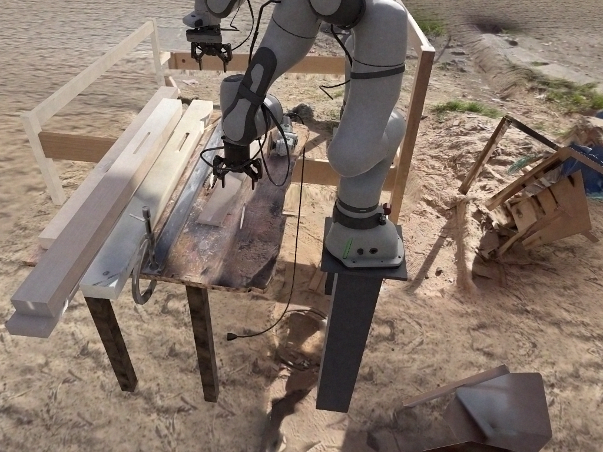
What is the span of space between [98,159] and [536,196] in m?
2.506

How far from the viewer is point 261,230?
1.287 meters

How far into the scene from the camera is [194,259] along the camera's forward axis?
1180 millimetres

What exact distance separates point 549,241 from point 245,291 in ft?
6.438

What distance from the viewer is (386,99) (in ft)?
2.989

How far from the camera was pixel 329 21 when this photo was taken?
82.8 centimetres

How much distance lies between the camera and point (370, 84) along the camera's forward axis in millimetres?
893

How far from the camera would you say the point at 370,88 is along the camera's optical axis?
898mm

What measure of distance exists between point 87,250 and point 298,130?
97.8 cm

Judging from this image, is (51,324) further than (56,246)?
No

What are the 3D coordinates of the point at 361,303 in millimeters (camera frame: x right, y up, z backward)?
(185, -238, -1326)

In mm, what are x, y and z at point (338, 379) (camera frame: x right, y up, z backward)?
(139, -574, -1612)

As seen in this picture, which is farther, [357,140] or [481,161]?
[481,161]

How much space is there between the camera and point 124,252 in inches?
44.04

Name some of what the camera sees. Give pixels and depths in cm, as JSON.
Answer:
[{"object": "large board", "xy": [111, 263], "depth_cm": 108.6}, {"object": "black grinder power cord", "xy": [232, 335], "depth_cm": 198.3}, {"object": "long metal bar", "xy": [178, 214], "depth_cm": 131.2}, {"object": "metal clamp", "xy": [150, 241], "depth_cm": 106.4}, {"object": "light wooden plank", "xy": [55, 290], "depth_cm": 96.4}]

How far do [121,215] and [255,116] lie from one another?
1.635ft

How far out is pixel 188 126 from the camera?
1.650 metres

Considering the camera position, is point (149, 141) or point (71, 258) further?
point (149, 141)
